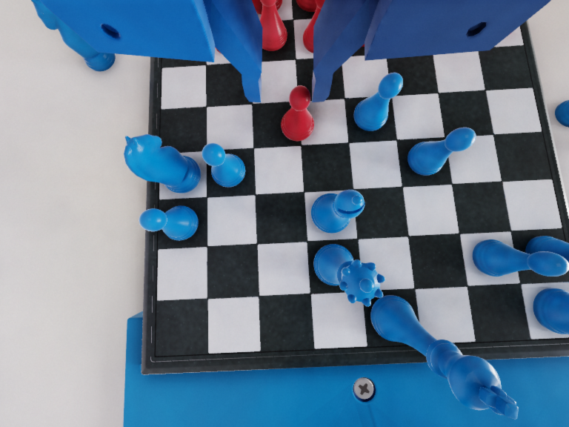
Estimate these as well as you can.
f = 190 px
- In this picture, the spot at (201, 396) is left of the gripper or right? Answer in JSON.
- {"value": "left"}
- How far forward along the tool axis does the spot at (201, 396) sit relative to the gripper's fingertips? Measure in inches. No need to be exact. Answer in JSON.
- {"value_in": 1}
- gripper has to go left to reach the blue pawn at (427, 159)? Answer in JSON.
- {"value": false}
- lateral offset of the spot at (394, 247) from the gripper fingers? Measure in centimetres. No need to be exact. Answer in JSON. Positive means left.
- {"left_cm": -5}
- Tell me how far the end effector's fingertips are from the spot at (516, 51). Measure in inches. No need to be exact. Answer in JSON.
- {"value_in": 5}
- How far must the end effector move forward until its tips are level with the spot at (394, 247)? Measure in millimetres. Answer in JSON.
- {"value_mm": 17}
